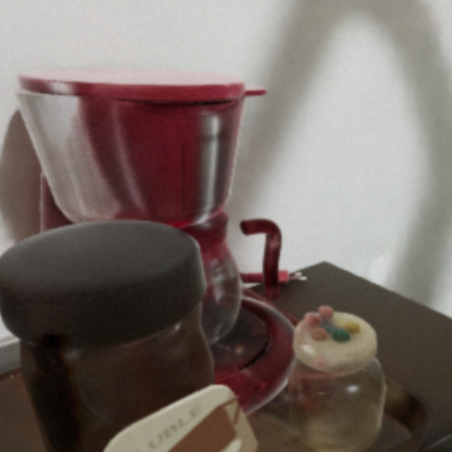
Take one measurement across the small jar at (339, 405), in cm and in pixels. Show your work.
Actual size ≈ 6.7 cm
Edges: (289, 404), (383, 407)
Apparent size = √((383 − 289)² + (407 − 404)²) = 94 px
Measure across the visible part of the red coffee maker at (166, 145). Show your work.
Actual size ≈ 14.2 cm
Edges: (36, 151), (239, 142)
Apparent size = √((239 − 36)² + (151 − 142)²) = 203 px
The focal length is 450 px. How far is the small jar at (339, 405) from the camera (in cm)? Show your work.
Distance from the camera = focal length × actual size ÷ apparent size = 450 × 6.7 ÷ 94 = 32.1 cm
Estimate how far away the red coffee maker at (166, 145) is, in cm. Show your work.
Distance from the camera = focal length × actual size ÷ apparent size = 450 × 14.2 ÷ 203 = 31.5 cm
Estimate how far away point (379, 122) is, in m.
0.674
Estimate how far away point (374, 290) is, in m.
0.572
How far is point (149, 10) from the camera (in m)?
0.418
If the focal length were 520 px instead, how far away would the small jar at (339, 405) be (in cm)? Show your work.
Distance from the camera = focal length × actual size ÷ apparent size = 520 × 6.7 ÷ 94 = 37.1 cm
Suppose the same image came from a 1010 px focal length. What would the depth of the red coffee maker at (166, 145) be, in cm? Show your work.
Distance from the camera = focal length × actual size ÷ apparent size = 1010 × 14.2 ÷ 203 = 70.7 cm
